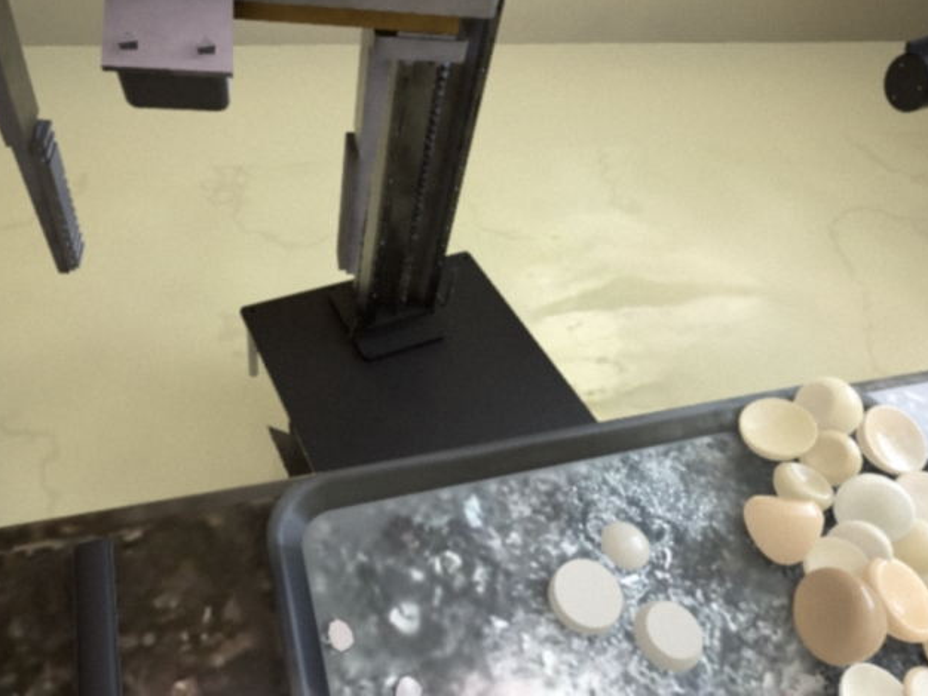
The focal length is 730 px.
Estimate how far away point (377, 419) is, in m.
1.23
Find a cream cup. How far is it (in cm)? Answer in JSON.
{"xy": [772, 435], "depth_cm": 48.1}
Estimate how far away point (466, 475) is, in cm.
44.3
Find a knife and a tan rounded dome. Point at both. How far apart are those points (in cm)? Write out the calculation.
Knife: pixel (104, 658), depth ≈ 34.7 cm
Tan rounded dome: pixel (854, 618), depth ≈ 37.8 cm
Difference in the image plane ≈ 37.6 cm
Depth difference = 37.8 − 34.7 = 3.1 cm
Distance = √(difference in the image plane² + depth difference²) = √(37.6² + 3.1²) = 37.7 cm
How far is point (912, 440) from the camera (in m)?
0.49
